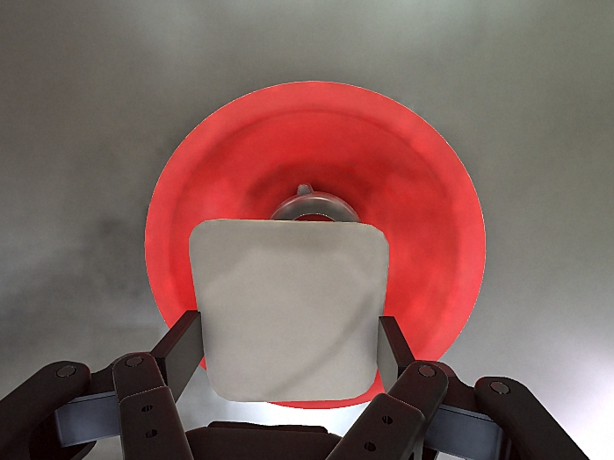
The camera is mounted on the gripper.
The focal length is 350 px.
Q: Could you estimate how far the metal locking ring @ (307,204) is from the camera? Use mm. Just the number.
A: 208
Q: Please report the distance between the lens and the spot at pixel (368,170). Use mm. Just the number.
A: 212
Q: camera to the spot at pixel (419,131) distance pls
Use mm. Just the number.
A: 166
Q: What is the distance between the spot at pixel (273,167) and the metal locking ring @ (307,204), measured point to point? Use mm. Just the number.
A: 34
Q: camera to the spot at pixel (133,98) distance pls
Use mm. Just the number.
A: 219
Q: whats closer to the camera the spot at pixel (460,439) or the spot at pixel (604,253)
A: spot at pixel (460,439)
